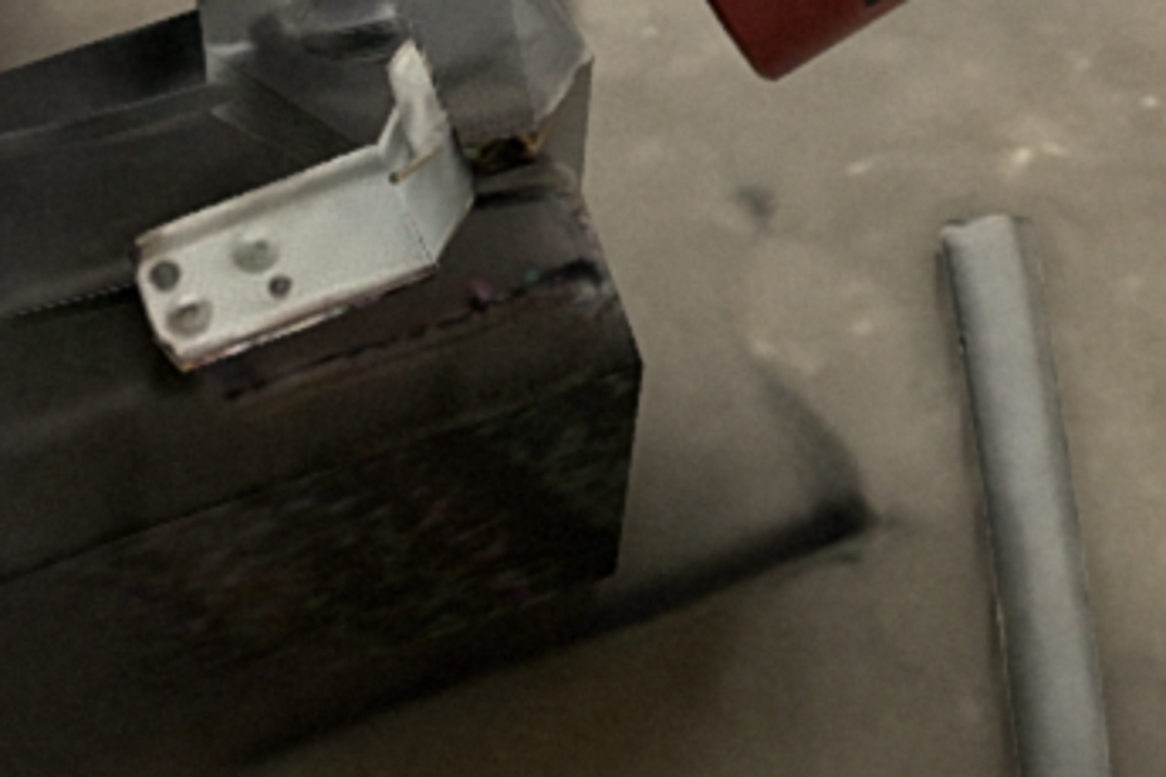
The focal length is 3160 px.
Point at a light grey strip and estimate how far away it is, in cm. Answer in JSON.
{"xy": [1052, 613], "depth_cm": 80.2}
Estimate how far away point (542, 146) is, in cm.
73.6
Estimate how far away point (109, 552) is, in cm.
68.7
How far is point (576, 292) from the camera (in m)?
0.719
